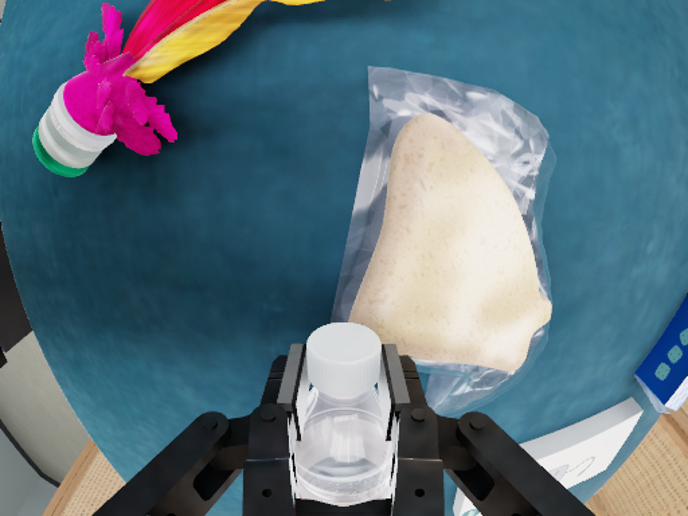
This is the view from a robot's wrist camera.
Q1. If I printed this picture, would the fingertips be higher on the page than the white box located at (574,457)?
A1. yes

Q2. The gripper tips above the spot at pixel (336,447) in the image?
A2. yes

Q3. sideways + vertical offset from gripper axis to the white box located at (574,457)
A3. 21.1 centimetres right, 14.9 centimetres down

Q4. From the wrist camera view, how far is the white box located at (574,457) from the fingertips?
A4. 25.9 centimetres

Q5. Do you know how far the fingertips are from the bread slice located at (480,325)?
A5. 6.8 centimetres

